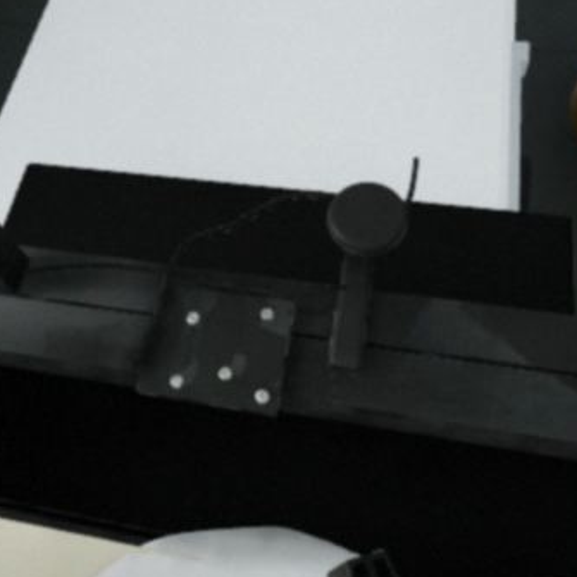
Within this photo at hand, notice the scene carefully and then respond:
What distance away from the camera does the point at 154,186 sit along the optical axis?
965 mm

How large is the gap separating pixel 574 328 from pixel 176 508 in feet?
1.047

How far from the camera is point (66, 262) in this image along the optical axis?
0.549m

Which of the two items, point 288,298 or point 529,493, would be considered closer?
point 288,298

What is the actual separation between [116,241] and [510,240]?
19.12 inches

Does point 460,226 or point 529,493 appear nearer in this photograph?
point 529,493

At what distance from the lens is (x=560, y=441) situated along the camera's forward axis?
47.8 cm

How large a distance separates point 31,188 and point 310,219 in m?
0.384

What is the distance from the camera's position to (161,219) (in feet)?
3.098

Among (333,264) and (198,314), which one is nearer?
(198,314)

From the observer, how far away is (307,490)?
586 millimetres

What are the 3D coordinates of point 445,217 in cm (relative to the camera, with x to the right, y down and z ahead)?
(19.1, -8.8, 91.6)

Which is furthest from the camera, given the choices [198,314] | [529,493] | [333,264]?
[333,264]

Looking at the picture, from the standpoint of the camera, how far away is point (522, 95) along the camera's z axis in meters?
1.484

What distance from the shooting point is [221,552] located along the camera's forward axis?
47.2cm

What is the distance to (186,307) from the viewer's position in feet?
1.703

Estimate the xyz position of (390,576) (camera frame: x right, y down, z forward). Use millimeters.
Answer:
(41, 117, 323)

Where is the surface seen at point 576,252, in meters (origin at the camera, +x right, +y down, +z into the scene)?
(0.504, -0.068, 1.342)

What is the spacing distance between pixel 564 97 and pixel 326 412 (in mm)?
1186

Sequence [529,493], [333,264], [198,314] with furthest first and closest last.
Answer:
[333,264] → [529,493] → [198,314]

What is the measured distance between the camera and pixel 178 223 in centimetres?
94.0

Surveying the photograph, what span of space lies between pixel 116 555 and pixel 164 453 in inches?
5.42

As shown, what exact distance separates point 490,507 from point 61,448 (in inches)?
13.18
